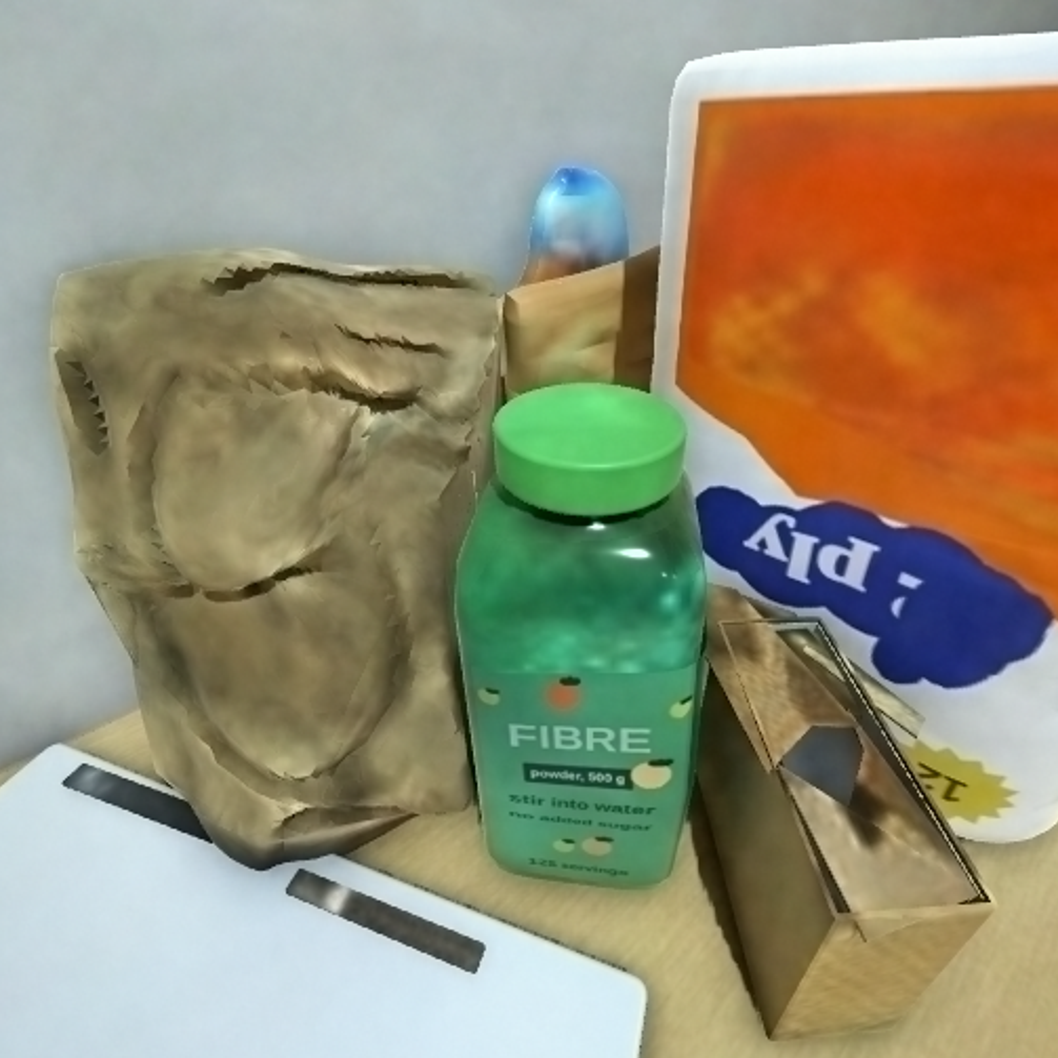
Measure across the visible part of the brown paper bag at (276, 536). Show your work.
True span: about 23.3 cm
Opposite edges: (276, 248), (276, 864)
Span in pixels = 864 - 248 = 616 px
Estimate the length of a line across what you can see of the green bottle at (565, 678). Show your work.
True span: about 7.3 cm
Opposite edges: (463, 678), (702, 678)
Span in pixels = 702 - 463 = 239 px
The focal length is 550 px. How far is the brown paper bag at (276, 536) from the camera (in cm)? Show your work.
Depth = focal length * true span / span in pixels = 550 * 23.3 / 616 = 20.8 cm
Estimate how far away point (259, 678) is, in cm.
21.4
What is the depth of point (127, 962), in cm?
19.6
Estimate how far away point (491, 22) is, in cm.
27.5
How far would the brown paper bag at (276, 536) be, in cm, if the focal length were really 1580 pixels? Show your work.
Depth = focal length * true span / span in pixels = 1580 * 23.3 / 616 = 59.8 cm
